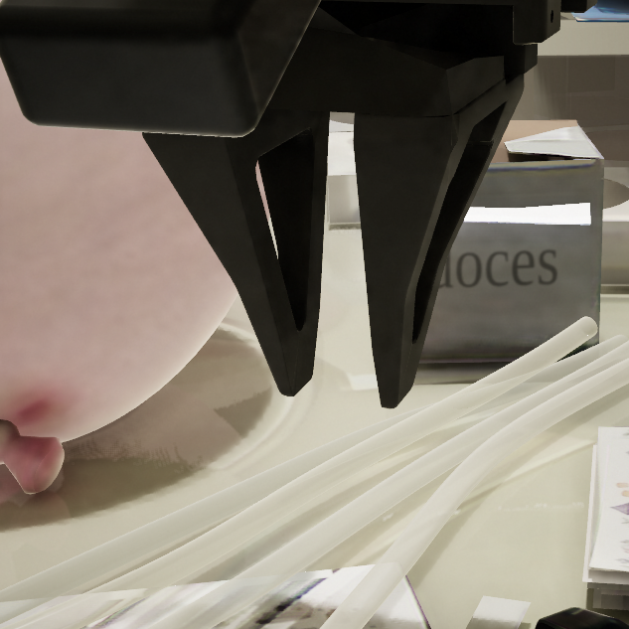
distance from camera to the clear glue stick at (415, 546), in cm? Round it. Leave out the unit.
39
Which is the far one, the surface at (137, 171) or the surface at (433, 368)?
surface at (433, 368)
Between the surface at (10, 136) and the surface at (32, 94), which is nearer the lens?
surface at (32, 94)
